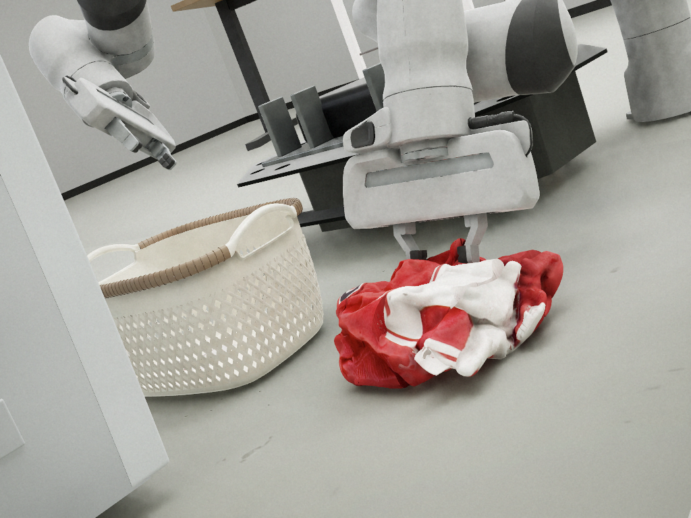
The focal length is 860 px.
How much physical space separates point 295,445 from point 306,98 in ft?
2.426

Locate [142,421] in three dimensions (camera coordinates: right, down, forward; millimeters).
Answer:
(-168, 135, 715)

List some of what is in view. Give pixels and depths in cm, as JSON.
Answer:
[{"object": "laundry basket", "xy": [164, 286], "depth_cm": 88.8}]

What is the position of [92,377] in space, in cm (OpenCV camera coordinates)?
(-20.2, 9.5, 68.9)

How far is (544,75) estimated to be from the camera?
853 mm

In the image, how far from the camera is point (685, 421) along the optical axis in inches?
22.03

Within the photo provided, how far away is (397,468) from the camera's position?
64.0cm

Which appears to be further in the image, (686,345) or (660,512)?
(686,345)

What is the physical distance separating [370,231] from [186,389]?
0.571m

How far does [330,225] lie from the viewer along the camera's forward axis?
1.413 m

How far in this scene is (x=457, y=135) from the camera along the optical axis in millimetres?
810

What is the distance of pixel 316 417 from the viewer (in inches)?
30.86

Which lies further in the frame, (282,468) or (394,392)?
(394,392)

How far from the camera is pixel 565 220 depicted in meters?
1.088

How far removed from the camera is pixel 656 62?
1404mm

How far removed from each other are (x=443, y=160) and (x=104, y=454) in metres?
0.404

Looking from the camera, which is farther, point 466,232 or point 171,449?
point 466,232

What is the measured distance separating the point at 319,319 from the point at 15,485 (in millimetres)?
436
